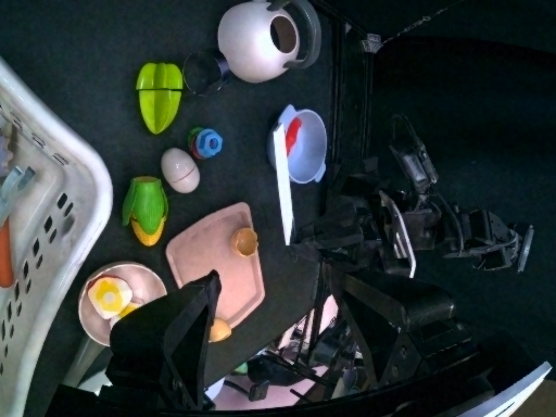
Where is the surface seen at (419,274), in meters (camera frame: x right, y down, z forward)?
(0.413, 0.192, 0.670)

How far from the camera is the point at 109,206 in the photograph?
0.148 meters

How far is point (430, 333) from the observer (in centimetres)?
6.7

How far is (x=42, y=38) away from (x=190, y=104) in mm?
198

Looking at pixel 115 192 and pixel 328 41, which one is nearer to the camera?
pixel 115 192

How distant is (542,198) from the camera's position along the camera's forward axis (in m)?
0.404

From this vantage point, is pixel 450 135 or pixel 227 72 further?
pixel 450 135

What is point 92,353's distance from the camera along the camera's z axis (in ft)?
0.718

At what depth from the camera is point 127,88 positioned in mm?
228

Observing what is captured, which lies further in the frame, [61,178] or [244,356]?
[244,356]

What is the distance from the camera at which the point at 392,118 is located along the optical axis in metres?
0.235

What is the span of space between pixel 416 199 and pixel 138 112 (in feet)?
1.009

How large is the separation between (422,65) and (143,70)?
2.101ft

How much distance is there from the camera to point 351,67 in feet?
1.856

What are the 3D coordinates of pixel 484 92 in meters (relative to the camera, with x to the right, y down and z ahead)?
(0.491, -0.274, 0.441)

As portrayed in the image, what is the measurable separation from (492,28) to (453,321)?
25.03 inches

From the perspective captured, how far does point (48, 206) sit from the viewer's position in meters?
0.183
